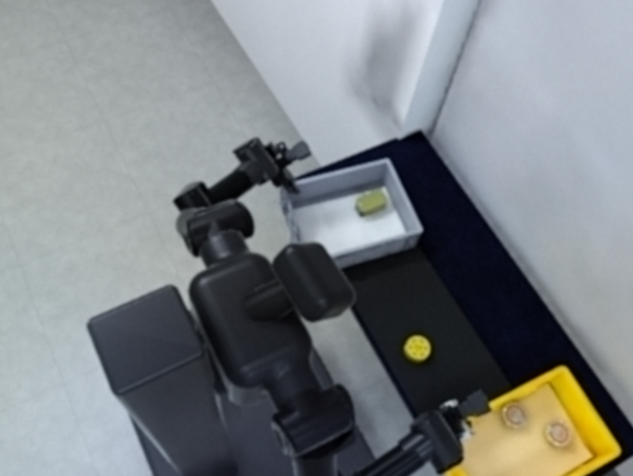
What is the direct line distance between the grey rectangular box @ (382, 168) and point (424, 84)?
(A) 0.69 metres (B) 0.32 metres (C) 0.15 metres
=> (B)
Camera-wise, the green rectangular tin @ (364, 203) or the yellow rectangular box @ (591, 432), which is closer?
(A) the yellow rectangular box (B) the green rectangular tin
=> (A)
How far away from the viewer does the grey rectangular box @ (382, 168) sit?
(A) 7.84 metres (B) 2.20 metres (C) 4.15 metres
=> (B)
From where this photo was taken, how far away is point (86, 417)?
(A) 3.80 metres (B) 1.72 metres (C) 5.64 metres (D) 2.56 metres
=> (D)
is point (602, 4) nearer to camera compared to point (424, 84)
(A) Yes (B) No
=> (A)
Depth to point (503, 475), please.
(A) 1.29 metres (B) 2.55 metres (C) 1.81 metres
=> (C)
